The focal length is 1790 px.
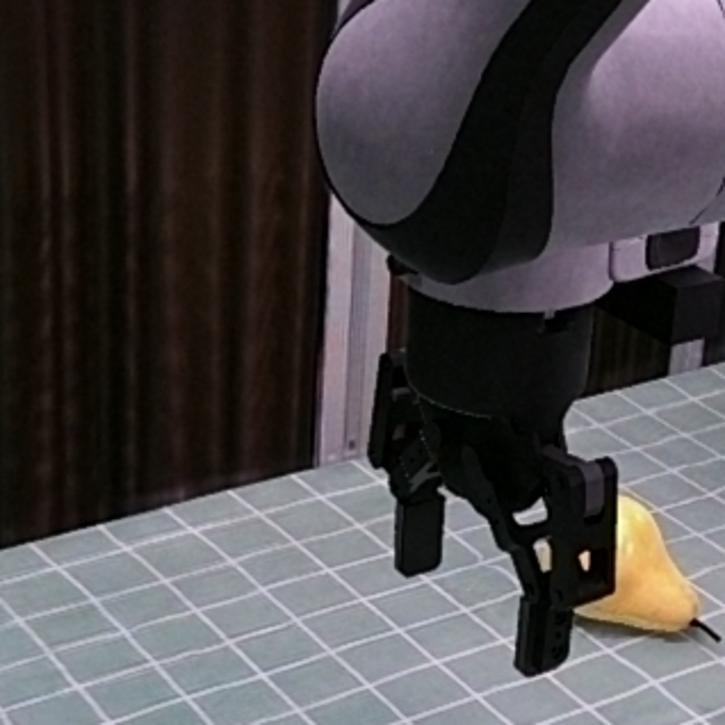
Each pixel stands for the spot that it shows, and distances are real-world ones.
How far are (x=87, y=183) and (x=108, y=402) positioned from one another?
163mm

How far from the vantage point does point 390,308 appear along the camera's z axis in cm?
134.5

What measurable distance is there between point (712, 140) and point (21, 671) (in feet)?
1.870

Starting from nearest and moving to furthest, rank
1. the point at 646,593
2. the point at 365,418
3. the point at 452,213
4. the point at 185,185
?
the point at 452,213, the point at 646,593, the point at 185,185, the point at 365,418

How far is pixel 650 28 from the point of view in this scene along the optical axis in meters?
0.544

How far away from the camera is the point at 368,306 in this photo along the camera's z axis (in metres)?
1.316

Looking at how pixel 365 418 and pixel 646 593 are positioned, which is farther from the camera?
pixel 365 418

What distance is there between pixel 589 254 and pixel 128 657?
44.1cm

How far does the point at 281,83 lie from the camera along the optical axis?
4.020 ft

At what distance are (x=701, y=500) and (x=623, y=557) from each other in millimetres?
196

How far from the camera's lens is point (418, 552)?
2.648ft

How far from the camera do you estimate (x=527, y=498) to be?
0.728 metres

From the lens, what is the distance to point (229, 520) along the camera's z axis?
1.149m

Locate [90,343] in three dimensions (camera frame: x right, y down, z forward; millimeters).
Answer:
(-189, -13, 1251)

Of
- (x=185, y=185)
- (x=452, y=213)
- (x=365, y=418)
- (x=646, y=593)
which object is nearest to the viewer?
(x=452, y=213)

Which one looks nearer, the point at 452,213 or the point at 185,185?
the point at 452,213

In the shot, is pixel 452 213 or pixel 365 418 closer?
pixel 452 213

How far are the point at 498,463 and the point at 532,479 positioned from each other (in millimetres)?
19

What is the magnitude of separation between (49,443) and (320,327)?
0.212m

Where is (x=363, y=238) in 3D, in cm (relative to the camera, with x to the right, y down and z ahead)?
(0.1, -8.9, 129.1)

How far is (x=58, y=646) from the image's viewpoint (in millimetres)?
1008

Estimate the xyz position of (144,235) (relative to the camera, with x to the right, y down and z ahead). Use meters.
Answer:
(-0.149, -0.086, 1.233)

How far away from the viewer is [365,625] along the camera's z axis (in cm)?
104.2
